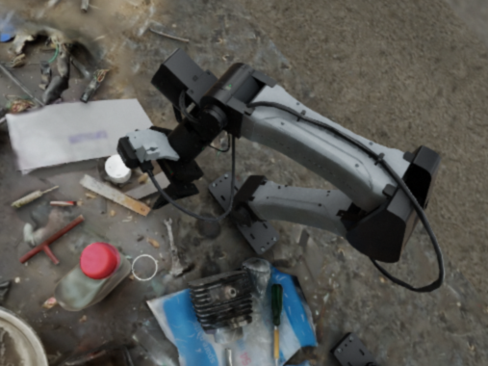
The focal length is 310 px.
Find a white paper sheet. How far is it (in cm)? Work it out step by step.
Pixel: (42, 141)
Opposite edges: (10, 141), (149, 119)
Size in the image = √((149 − 10)² + (141 − 119)²) = 141 px
Actual size ≈ 31.6 cm
Depth = focal length × actual size ÷ size in the image = 310 × 31.6 ÷ 141 = 69.5 cm
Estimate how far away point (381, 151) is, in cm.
33.2
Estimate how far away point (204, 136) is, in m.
0.461
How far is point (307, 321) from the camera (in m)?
0.703
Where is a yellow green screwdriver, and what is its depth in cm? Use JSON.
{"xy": [278, 303], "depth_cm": 67.8}
